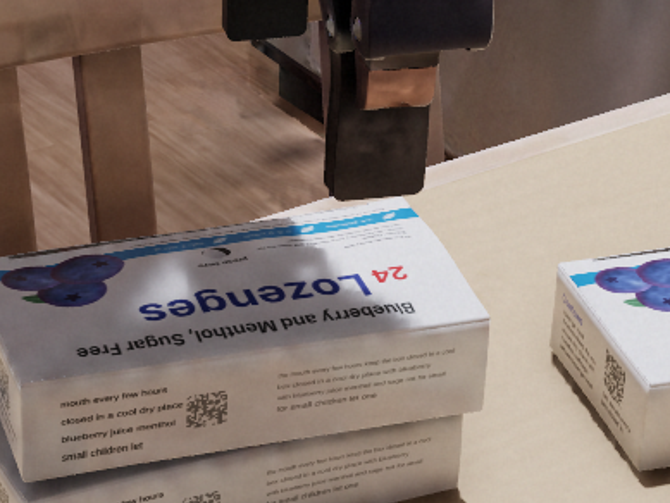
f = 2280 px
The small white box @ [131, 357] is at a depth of 21.6in.
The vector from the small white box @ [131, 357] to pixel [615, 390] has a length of 5.8in.
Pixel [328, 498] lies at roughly 23.3in from the camera.
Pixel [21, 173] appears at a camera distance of 31.1in.
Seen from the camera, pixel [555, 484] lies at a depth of 24.1in.
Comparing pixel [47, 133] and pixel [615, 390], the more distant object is pixel [47, 133].
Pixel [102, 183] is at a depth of 31.7in.
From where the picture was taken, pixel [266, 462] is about 22.7in away.
